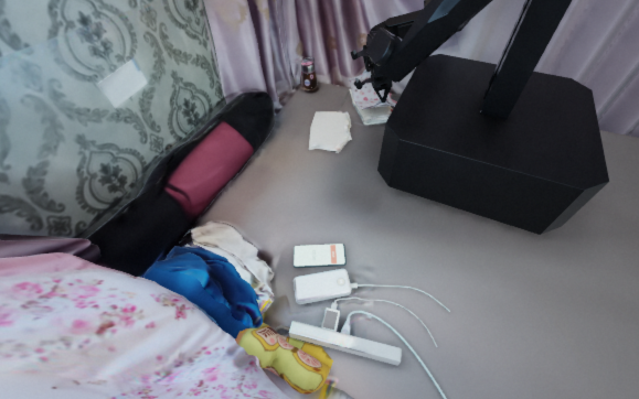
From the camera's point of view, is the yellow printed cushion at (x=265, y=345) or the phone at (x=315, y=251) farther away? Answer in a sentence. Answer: Ranking the phone at (x=315, y=251) and the yellow printed cushion at (x=265, y=345) by depth, the farther comes out as the phone.
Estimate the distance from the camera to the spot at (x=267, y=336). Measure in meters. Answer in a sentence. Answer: The spot at (x=267, y=336) has a depth from the camera of 0.679 meters.
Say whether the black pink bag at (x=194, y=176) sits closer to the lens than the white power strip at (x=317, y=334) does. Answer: no
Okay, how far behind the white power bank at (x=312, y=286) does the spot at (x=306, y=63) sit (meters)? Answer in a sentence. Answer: The extra depth of the spot at (x=306, y=63) over the white power bank at (x=312, y=286) is 0.601 meters.
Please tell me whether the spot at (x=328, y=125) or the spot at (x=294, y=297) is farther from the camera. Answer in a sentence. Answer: From the camera's viewpoint, the farther of the spot at (x=328, y=125) and the spot at (x=294, y=297) is the spot at (x=328, y=125).
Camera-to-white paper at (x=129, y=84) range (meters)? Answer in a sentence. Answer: From the lens, the white paper at (x=129, y=84) is about 0.858 meters away.
